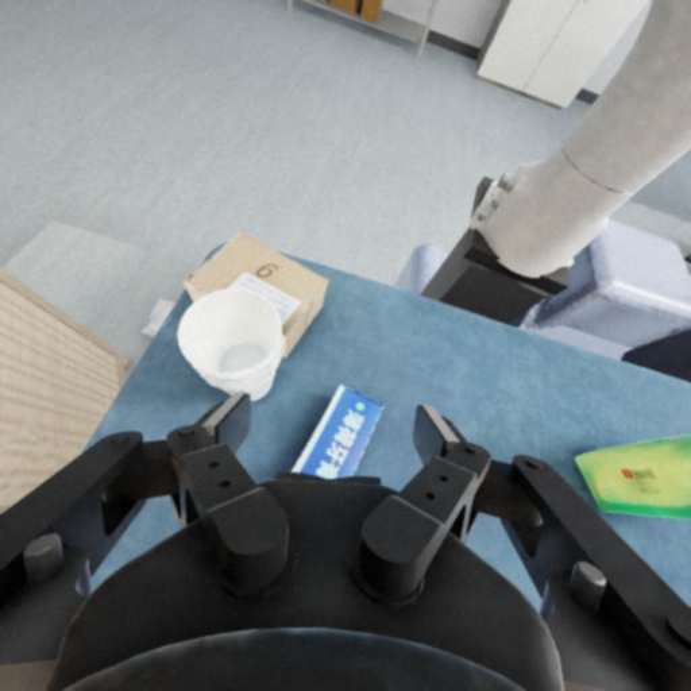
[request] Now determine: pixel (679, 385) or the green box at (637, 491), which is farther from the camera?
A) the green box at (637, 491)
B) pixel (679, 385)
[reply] B
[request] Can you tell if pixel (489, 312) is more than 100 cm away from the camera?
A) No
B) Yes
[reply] A
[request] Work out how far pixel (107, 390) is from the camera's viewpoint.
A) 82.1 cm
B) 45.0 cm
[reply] A
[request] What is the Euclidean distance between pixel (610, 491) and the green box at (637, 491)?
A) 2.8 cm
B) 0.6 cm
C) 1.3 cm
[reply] A
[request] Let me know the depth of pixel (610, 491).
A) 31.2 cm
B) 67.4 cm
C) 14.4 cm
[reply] A
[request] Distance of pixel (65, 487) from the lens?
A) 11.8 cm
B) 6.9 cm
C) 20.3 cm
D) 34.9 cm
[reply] B
